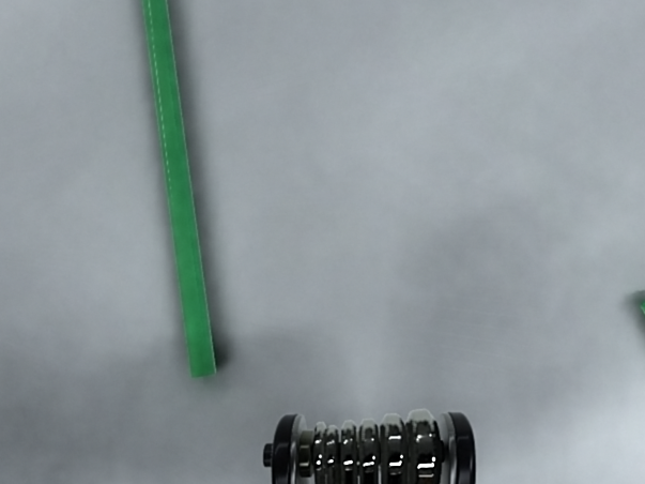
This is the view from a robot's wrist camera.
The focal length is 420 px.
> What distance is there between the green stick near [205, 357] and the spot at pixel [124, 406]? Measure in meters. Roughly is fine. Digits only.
0.04
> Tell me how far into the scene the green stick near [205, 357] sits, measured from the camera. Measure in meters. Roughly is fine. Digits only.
0.14
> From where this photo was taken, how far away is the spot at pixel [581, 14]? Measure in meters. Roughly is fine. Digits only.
0.15
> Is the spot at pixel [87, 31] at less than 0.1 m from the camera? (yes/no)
no
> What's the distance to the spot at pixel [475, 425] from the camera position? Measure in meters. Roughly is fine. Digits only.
0.13
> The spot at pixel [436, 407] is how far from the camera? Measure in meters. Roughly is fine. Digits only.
0.13
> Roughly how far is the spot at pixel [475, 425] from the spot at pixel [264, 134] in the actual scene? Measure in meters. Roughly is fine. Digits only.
0.12
